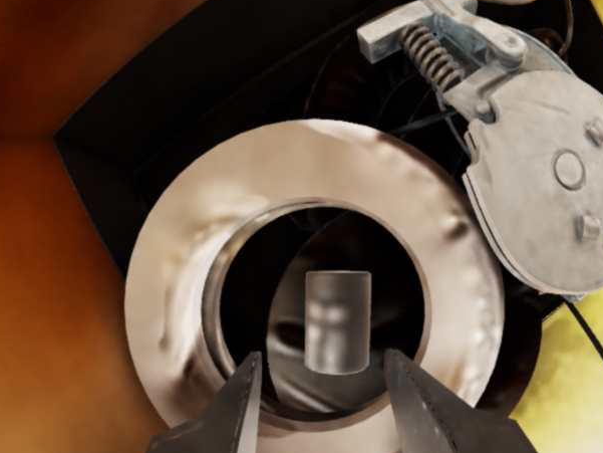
Determine whether the point at (114, 75) is positioned at a distance of less than 200 mm from the camera. Write 1 for yes and 0 for no.
1
Determine whether the small metal cylinder @ (345, 333) is positioned at a distance of less than 43 mm from the camera. Write 1 for yes and 0 for no.
0
Determine whether the grey metal mechanism @ (543, 188) is positioned at a distance of less than 200 mm from the camera. Write 1 for yes and 0 for no.
1
Determine whether the thick metal ring @ (220, 354) is positioned at a distance of less than 200 mm from the camera. Write 1 for yes and 0 for no.
1
Determine whether the point at (58, 208) is positioned at a distance of less than 45 mm from the camera. Write 1 for yes and 0 for no.
0
